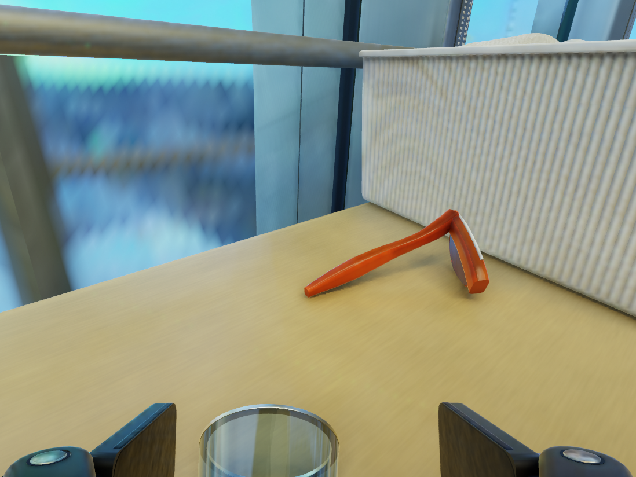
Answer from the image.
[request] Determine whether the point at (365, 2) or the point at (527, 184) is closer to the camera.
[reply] point at (527, 184)
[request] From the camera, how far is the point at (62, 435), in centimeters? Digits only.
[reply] 16.2
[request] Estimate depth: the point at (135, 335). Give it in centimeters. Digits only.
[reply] 22.6
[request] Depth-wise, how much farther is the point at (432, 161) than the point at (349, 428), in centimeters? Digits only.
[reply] 20.5
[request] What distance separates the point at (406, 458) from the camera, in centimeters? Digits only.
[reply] 16.5
